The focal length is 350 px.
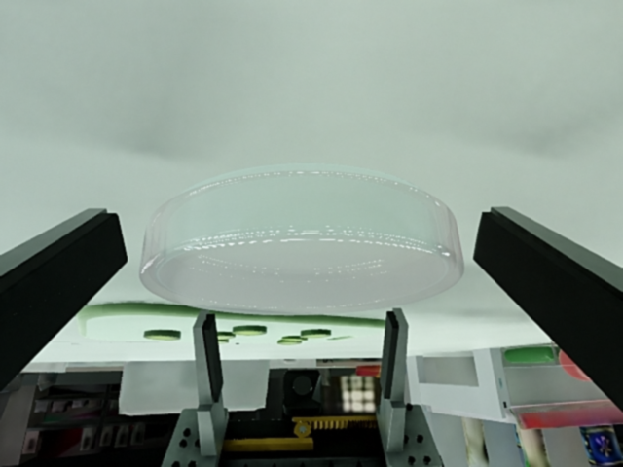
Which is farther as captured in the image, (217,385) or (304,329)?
(304,329)

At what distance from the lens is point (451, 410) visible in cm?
96.1

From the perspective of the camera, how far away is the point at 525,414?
778mm

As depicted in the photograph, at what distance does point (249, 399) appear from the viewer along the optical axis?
1112mm

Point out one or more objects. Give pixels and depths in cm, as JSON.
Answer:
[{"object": "clear round shallow dish", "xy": [337, 266], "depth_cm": 9.7}, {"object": "green cucumber slice", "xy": [172, 333], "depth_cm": 32.3}]

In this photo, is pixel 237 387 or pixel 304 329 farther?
pixel 237 387

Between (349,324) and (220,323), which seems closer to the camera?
(220,323)

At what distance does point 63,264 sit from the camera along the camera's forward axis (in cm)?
6.1

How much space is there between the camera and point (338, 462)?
0.191 meters

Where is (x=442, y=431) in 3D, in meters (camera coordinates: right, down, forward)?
(0.397, 0.601, 1.076)

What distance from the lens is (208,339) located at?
0.525 ft

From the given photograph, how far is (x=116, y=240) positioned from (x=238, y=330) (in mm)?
246

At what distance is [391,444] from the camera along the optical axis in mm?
183

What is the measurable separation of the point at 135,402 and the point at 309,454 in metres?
1.016

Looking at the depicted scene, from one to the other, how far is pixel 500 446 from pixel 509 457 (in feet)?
0.136

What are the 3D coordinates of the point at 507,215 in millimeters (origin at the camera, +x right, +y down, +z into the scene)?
(42, -4, 77)

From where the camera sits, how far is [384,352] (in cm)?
17.7

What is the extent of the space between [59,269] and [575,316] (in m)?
0.083
